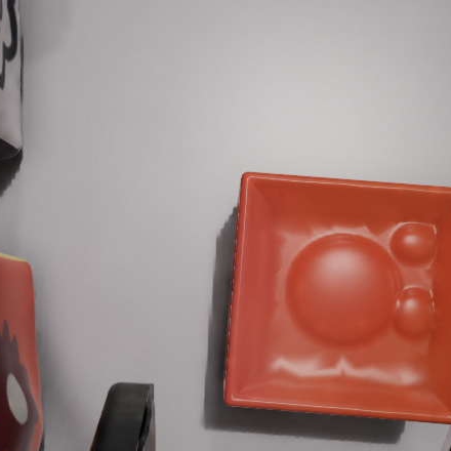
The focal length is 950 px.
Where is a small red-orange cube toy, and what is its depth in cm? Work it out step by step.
Position in the image: (369, 294)
Opposite edges: (341, 414), (359, 180)
Size in pixels = √((359 − 341)² + (414 − 180)²) = 235 px
True size ≈ 5.3 cm
Depth = focal length × true size / size in pixels = 950 × 5.3 / 235 = 21.4 cm
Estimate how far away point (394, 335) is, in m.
0.216
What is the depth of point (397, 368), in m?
0.215
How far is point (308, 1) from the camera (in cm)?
27.2
